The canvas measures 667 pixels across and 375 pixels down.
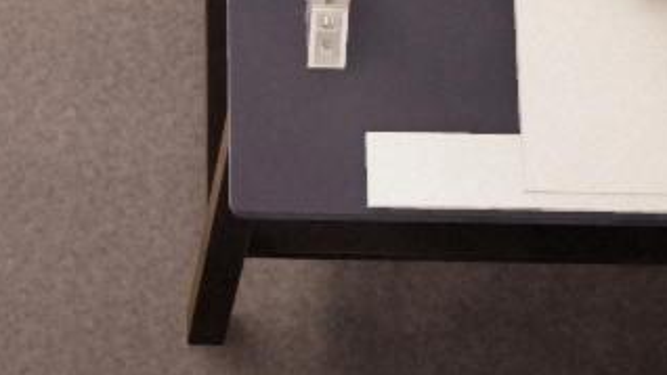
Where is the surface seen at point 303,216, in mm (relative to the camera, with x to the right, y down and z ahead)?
(-16, 15, 1738)

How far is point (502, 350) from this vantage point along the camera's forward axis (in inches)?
89.54

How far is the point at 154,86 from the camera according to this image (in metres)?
2.316

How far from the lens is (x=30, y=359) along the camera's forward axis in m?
2.237

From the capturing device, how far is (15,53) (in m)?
2.314

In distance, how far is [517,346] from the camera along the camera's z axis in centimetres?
227.6

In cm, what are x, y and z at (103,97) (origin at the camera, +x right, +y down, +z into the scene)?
(-15.6, -6.1, 230.9)

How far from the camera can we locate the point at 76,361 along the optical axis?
2.240 metres

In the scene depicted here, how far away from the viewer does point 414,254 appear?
2.105 m

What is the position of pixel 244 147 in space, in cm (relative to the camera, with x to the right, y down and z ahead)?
(-4.6, -2.0, 174.3)

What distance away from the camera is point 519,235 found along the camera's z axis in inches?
83.30

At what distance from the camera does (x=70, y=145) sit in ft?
7.526
